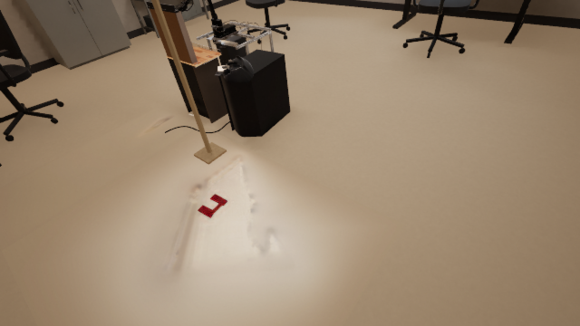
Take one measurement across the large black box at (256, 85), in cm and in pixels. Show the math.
True size ≈ 61.1 cm
Edges: (248, 54), (268, 131)
Apparent size = √((268 − 248)² + (131 − 54)²) = 80 px
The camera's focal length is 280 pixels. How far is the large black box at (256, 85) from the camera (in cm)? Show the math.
Depth = focal length × true size ÷ apparent size = 280 × 61.1 ÷ 80 = 213.8 cm
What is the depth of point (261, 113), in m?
2.19
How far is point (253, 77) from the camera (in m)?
1.98
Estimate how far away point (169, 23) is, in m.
2.03
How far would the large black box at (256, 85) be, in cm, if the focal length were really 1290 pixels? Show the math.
Depth = focal length × true size ÷ apparent size = 1290 × 61.1 ÷ 80 = 985.2 cm
